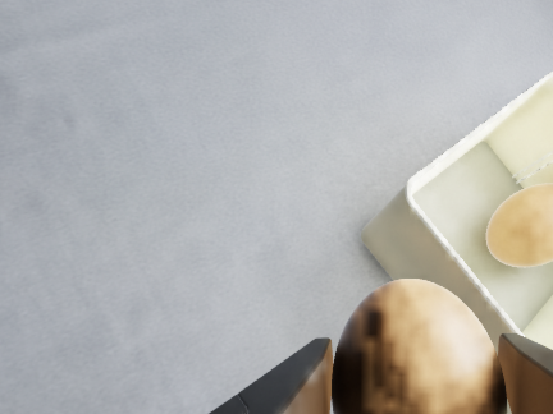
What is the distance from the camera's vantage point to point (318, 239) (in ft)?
0.707

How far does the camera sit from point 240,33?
252 mm

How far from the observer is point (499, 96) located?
0.260 metres

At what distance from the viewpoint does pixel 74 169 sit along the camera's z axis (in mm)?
218

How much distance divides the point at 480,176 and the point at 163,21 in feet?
0.651

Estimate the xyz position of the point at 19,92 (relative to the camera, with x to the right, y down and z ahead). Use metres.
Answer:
(-0.108, -0.050, 0.228)

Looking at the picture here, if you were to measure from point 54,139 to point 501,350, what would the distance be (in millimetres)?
210

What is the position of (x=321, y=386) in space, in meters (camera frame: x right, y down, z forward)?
(0.011, 0.039, 0.086)

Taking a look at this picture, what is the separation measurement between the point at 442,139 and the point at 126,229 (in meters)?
0.181

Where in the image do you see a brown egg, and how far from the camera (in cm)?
(426, 380), 7.5 cm

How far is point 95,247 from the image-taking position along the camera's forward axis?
20.7cm

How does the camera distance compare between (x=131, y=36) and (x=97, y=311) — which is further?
(x=131, y=36)

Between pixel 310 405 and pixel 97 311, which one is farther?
pixel 97 311

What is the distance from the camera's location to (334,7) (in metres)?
0.267

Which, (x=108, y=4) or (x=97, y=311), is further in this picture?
(x=108, y=4)

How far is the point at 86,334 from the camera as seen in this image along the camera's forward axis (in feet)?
0.637

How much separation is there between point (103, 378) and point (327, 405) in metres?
0.129

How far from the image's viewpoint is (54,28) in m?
0.241
